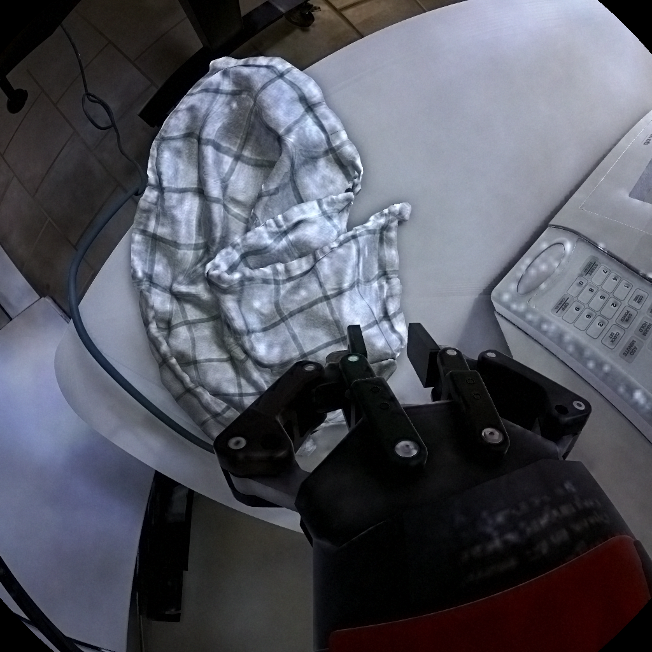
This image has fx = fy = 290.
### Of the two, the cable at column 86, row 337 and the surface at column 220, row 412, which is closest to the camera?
The cable at column 86, row 337, I think.

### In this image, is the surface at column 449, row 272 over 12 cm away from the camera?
Yep

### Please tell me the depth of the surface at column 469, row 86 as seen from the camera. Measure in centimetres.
Somewhere near 16.1 cm.

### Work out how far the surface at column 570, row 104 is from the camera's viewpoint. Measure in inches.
Estimated at 6.6 in.

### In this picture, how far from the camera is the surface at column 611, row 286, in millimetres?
About 135 mm from the camera.

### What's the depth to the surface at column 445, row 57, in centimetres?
About 14.8 cm.

